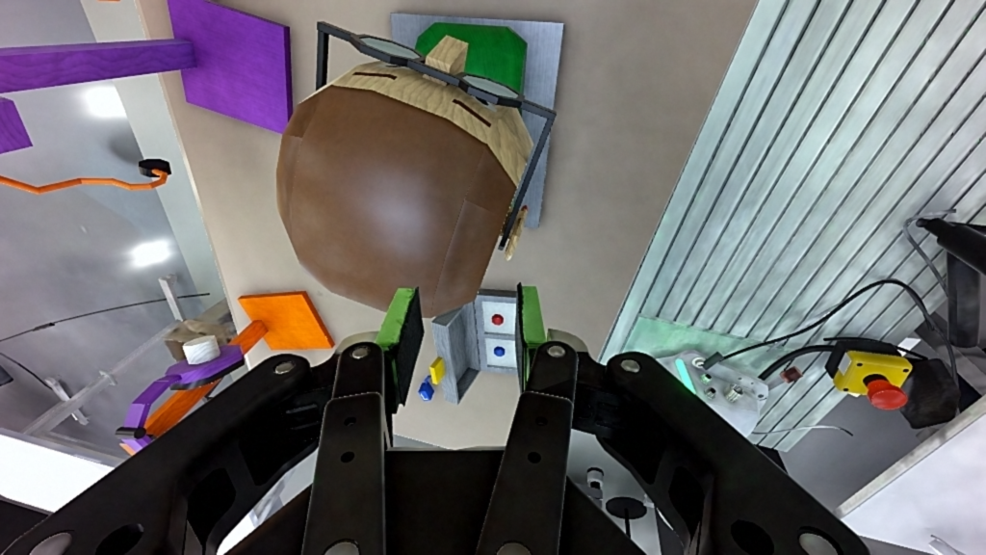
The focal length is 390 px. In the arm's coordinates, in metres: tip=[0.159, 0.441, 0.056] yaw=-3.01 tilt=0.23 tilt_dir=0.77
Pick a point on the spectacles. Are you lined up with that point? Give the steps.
Spectacles: at (505, 98)
Spot straight below the gripper: (499, 229)
Error right in the picture ≈ -0.003 m
Error up in the picture ≈ 0.061 m
Picture right, in the arm's axes = (cos(yaw), sin(yaw)) = (cos(-3.01), sin(-3.01)) = (-0.991, -0.131)
Picture up, in the arm's axes = (-sin(yaw), cos(yaw)) = (0.131, -0.991)
Move = error right · picture right + error up · picture up = -0.003 · (-0.991, -0.131) + 0.061 · (0.131, -0.991) = (0.011, -0.060) m
Target = tip + move = (0.159, 0.441) + (0.011, -0.060) = (0.170, 0.381) m
Distance to move = √(0.011² + (-0.060)²) = 0.061 m
Lined up (within 0.02 m)? 0.061 ≥ 0.02, so no
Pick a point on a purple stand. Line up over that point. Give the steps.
Purple stand: at (251, 78)
Spot straight below the gripper: (499, 229)
Error right in the picture ≈ -0.311 m
Error up in the picture ≈ 0.040 m
Picture right, in the arm's axes = (cos(yaw), sin(yaw)) = (cos(-3.01), sin(-3.01)) = (-0.991, -0.131)
Picture up, in the arm's axes = (-sin(yaw), cos(yaw)) = (0.131, -0.991)
Move = error right · picture right + error up · picture up = -0.311 · (-0.991, -0.131) + 0.040 · (0.131, -0.991) = (0.313, 0.001) m
Target = tip + move = (0.159, 0.441) + (0.313, 0.001) = (0.472, 0.442) m
Distance to move = √(0.313² + 0.001²) = 0.313 m
Lined up to begin with (within 0.02 m)? 0.313 ≥ 0.02, so no
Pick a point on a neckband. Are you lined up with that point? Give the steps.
Neckband: at (164, 167)
Spot straight below the gripper: (499, 229)
Error right in the picture ≈ -0.328 m
Error up in the picture ≈ -0.018 m, ignoring height (the point only appears above the landing spot because of the viewpoint)
Picture right, in the arm's axes = (cos(yaw), sin(yaw)) = (cos(-3.01), sin(-3.01)) = (-0.991, -0.131)
Picture up, in the arm's axes = (-sin(yaw), cos(yaw)) = (0.131, -0.991)
Move = error right · picture right + error up · picture up = -0.328 · (-0.991, -0.131) + (-0.018) · (0.131, -0.991) = (0.323, 0.061) m
Target = tip + move = (0.159, 0.441) + (0.323, 0.061) = (0.482, 0.502) m
Distance to move = √(0.323² + 0.061²) = 0.329 m
Lined up (within 0.02 m)? 0.329 ≥ 0.02, so no
